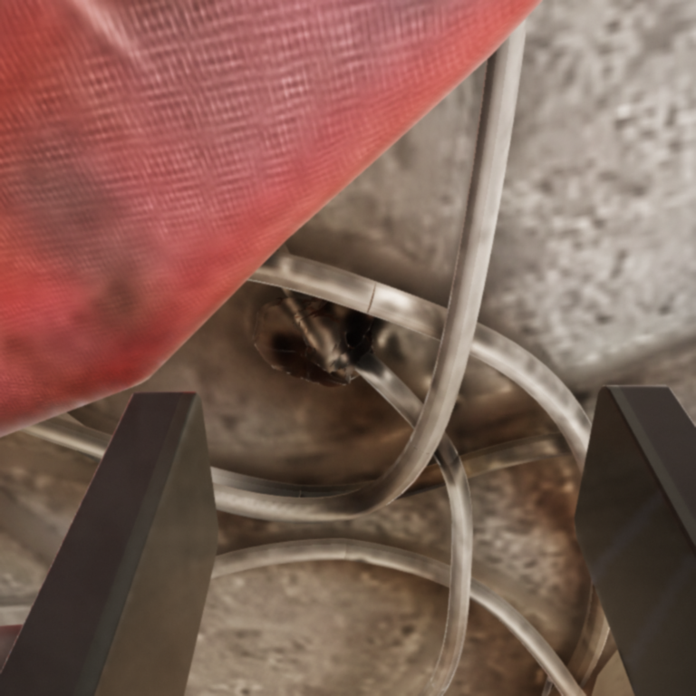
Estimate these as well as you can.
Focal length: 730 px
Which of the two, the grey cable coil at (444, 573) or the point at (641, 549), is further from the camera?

The grey cable coil at (444, 573)

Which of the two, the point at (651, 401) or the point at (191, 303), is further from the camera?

The point at (191, 303)

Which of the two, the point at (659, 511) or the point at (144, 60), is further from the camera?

The point at (144, 60)

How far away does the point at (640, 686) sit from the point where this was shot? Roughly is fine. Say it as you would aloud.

Seven centimetres

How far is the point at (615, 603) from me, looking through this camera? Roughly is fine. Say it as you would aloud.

Seven centimetres

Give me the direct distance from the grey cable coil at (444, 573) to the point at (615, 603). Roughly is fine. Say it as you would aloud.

Fifteen centimetres

